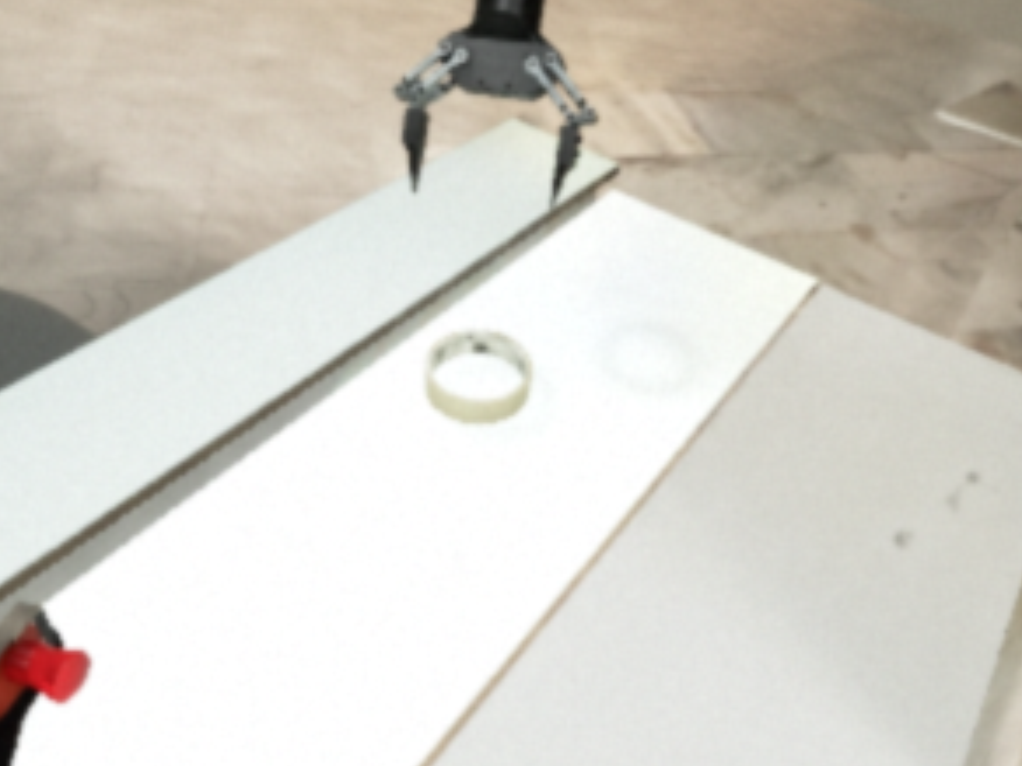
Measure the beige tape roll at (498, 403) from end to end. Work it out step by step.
True size ≈ 9.0 cm
Endpoints: (423, 376), (532, 376)
Apparent size = 532 - 423 = 109 px
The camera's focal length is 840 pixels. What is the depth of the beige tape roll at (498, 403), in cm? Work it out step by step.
Depth = focal length × true size / apparent size = 840 × 9.0 / 109 = 69.4 cm
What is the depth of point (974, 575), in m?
0.58
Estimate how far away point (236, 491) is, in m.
0.58
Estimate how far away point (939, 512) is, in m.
0.62
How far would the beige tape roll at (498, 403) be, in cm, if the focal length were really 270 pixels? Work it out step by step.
Depth = focal length × true size / apparent size = 270 × 9.0 / 109 = 22.3 cm
